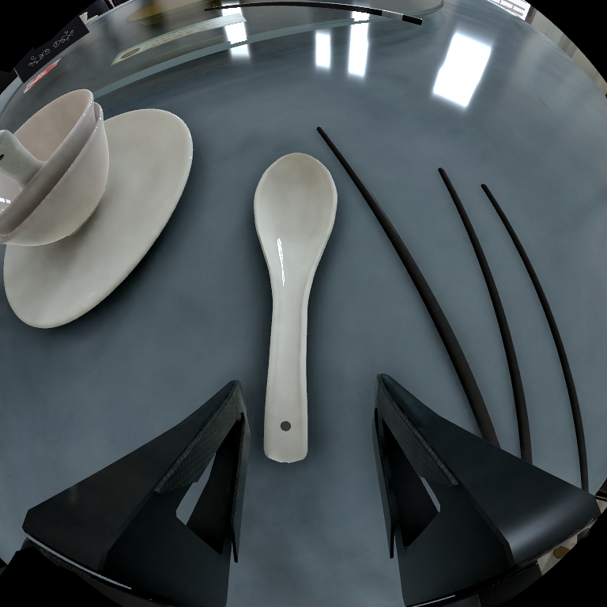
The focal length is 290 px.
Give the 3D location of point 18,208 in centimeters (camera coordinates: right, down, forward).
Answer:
(-13.9, -4.7, 8.5)

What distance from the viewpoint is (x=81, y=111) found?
119 mm

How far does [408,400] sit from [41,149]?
27.2 centimetres

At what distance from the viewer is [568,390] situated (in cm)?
11.2

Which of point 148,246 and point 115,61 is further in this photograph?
point 115,61

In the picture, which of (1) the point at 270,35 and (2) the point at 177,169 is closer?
(2) the point at 177,169

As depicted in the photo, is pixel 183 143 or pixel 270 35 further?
pixel 270 35

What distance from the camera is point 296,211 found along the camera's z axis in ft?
0.489

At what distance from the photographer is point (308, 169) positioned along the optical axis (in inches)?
5.83

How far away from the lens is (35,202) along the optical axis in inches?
3.65

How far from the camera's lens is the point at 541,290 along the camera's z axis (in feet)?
0.424

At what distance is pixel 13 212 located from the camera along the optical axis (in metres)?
0.084

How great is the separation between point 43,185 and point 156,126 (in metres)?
0.107

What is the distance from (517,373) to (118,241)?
23.6 cm

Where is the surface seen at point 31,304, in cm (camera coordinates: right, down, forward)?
(-17.9, 0.1, 12.8)

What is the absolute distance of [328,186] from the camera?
0.465ft

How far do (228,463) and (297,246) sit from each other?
10.2cm
